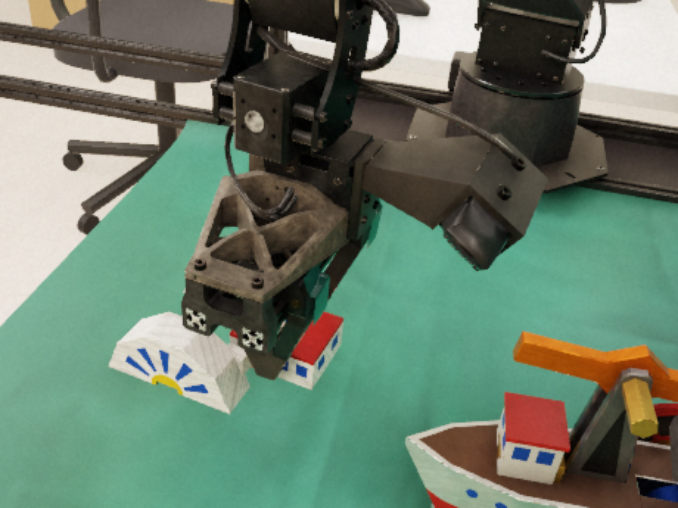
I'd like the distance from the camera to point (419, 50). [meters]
1.143
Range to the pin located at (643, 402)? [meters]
0.336
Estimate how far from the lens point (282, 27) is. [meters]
0.328
